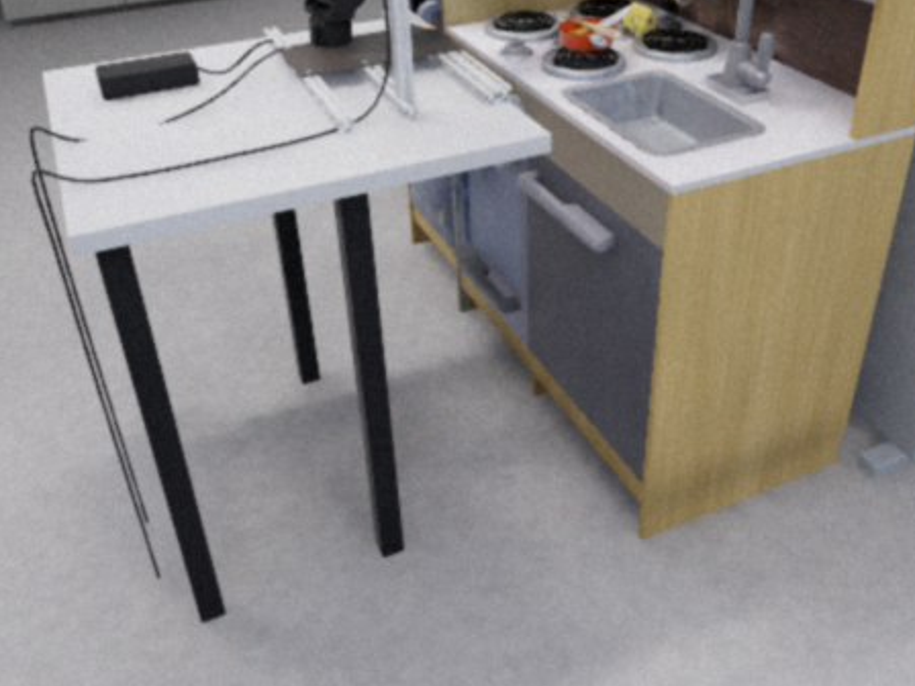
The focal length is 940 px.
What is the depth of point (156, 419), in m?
1.132
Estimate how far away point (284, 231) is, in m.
1.601
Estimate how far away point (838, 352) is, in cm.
141.8
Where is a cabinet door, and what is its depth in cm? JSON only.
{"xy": [597, 360], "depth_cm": 142.3}
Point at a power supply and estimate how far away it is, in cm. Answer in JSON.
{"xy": [109, 74], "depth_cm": 125.9}
